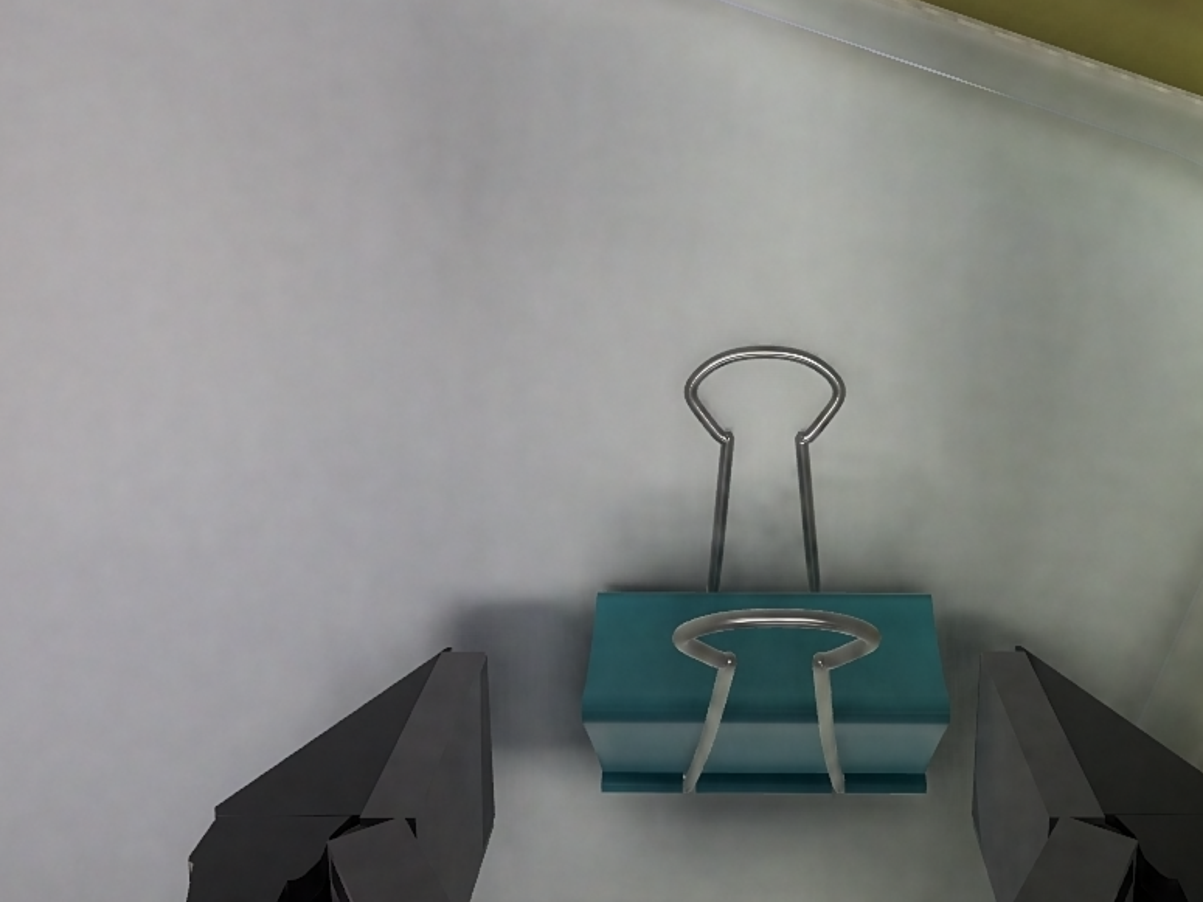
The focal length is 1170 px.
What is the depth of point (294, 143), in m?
0.17
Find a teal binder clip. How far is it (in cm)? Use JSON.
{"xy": [871, 697], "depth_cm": 15.9}
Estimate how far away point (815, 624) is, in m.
0.13
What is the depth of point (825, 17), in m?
0.15
